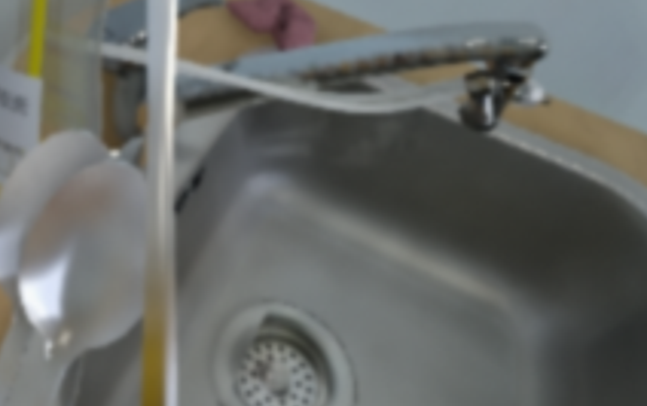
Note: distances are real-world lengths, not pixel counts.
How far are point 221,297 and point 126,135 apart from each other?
0.201 m

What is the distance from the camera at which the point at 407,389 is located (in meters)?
0.555

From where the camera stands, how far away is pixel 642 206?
0.558 meters

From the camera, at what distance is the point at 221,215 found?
0.576m

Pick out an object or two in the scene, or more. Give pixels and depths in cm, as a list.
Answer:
- pink cloth (279, 16): 56.0 cm
- steel drain strainer (273, 364): 52.9 cm

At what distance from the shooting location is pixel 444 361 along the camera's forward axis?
1.923 ft

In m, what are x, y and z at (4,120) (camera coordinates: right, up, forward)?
(-0.150, 0.037, 0.266)

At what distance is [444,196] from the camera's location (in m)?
0.615

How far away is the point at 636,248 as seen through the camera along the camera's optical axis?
565 millimetres

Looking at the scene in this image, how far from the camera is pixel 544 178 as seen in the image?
1.901 ft

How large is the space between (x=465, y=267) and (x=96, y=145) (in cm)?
55.9

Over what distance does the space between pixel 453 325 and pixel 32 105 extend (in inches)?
17.91

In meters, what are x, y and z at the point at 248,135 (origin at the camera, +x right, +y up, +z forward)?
(-0.072, 0.063, 0.563)

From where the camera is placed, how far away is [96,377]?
39.1 cm
